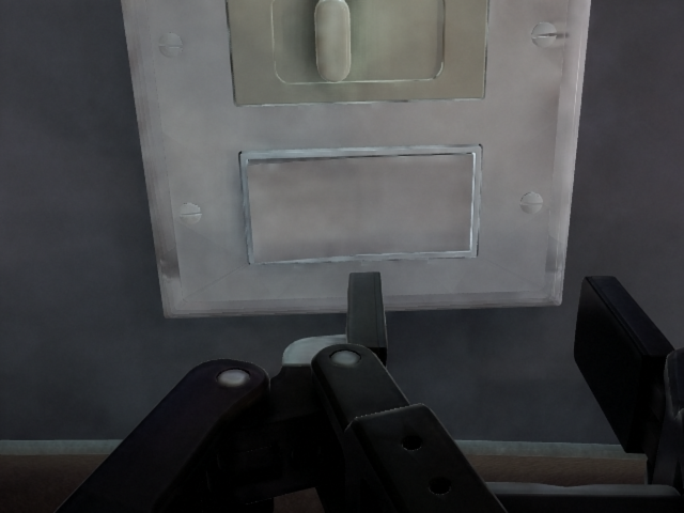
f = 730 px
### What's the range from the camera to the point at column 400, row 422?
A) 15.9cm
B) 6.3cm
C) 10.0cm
C

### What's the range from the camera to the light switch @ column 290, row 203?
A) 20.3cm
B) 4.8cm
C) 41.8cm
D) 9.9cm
A

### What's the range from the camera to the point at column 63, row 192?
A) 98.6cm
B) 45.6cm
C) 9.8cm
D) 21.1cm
D

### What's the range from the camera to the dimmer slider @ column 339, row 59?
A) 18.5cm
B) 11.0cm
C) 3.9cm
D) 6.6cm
A

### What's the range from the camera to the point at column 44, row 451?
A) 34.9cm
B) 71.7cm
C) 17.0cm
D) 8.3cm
C

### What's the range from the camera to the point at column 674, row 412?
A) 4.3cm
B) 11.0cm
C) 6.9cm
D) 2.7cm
B

